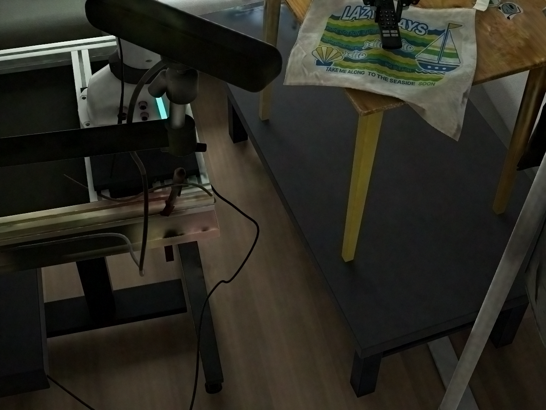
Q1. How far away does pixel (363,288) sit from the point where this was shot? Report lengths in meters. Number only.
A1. 1.93

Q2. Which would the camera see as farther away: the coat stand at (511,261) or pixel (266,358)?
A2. pixel (266,358)

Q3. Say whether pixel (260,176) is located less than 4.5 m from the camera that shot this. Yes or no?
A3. yes

